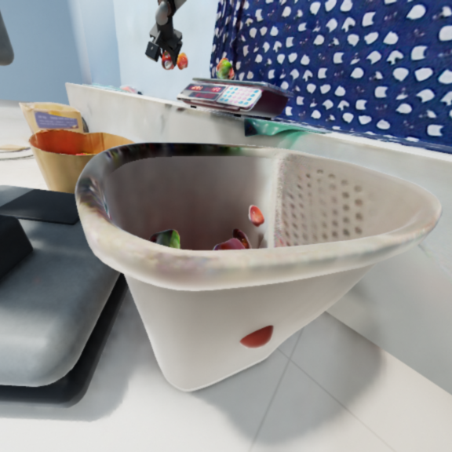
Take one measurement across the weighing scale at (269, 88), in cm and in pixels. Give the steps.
Actual size: about 33.6 cm
Edge pixels: (203, 77), (291, 91)
Size in pixels = sqrt((291 - 203)^2 + (91 - 77)^2) = 89 px
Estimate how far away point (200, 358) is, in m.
0.237
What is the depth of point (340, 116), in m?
0.700
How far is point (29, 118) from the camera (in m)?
1.137
